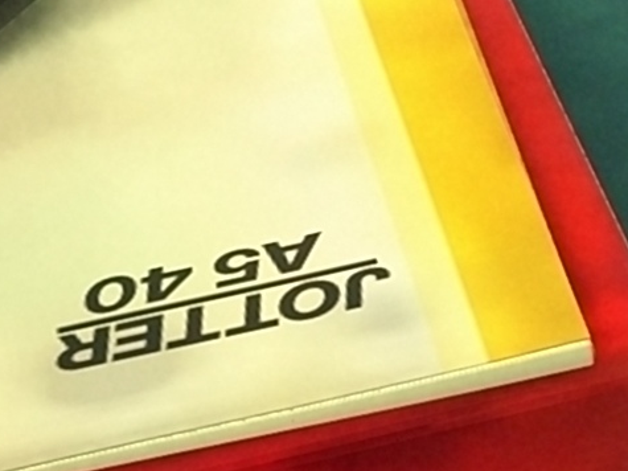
the point at (226,154) range from camera - 423 millimeters
the point at (77,203) range from camera - 420 millimeters
the point at (522,380) range from camera - 383 millimeters
the point at (504,439) range from camera - 382 millimeters
the point at (516,347) range from camera - 382 millimeters
the point at (235,195) range from camera - 416 millimeters
camera depth of the point at (45,163) - 428 millimeters
